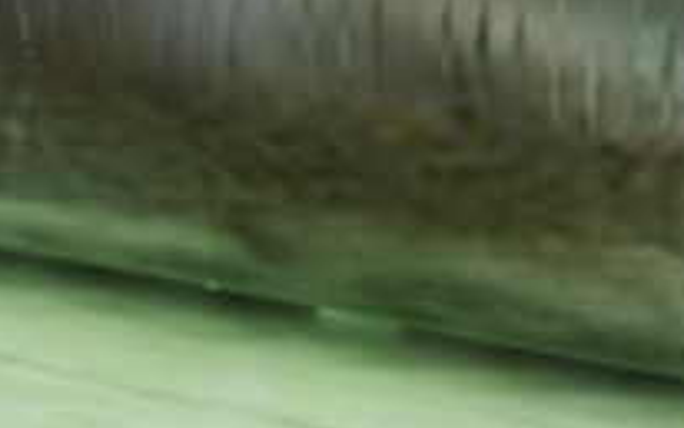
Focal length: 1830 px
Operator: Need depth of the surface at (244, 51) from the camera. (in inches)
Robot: Roughly 5.1 in.
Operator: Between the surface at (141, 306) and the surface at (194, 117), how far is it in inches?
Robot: Around 0.9 in.
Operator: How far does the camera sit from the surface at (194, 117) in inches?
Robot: Roughly 5.2 in from the viewpoint.
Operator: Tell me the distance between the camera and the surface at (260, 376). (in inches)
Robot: Looks like 5.3 in.
